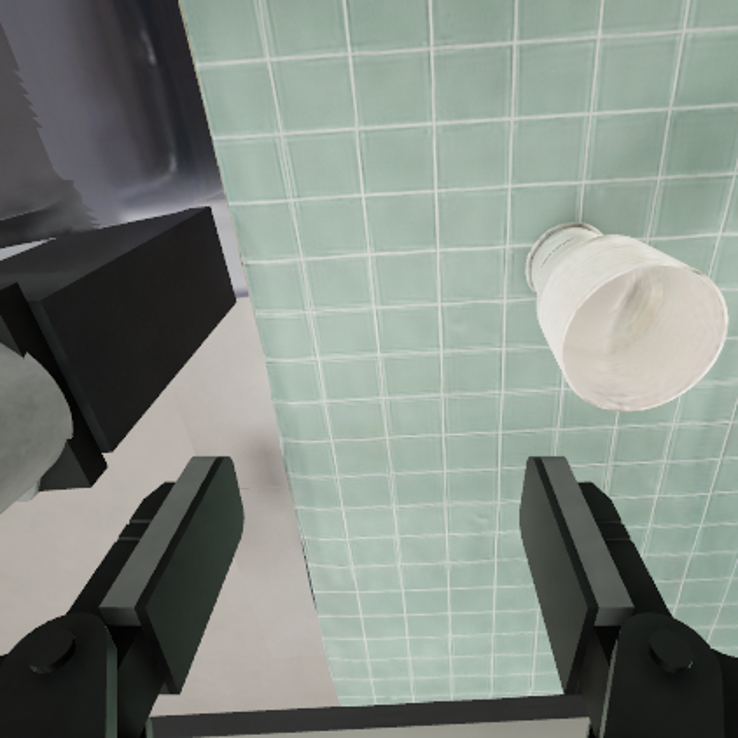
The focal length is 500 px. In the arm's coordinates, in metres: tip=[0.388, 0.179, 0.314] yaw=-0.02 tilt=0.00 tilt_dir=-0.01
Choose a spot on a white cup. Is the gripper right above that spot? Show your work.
White cup: at (618, 341)
Spot straight below the gripper: (398, 222)
Error right in the picture ≈ 0.136 m
Error up in the picture ≈ -0.057 m
Picture right, in the arm's axes = (cos(yaw), sin(yaw)) = (cos(-0.02), sin(-0.02)) = (1.000, -0.020)
Picture up, in the arm's axes = (-sin(yaw), cos(yaw)) = (0.020, 1.000)
Move = error right × picture right + error up × picture up = 0.136 × (1.000, -0.020) + (-0.057) × (0.020, 1.000) = (0.135, -0.060) m
Target = tip + move = (0.388, 0.179) + (0.135, -0.060) = (0.523, 0.119) m
Distance to move = √(0.135² + (-0.060)²) = 0.148 m
Lined up (within 0.02 m)? 0.148 ≥ 0.02, so no
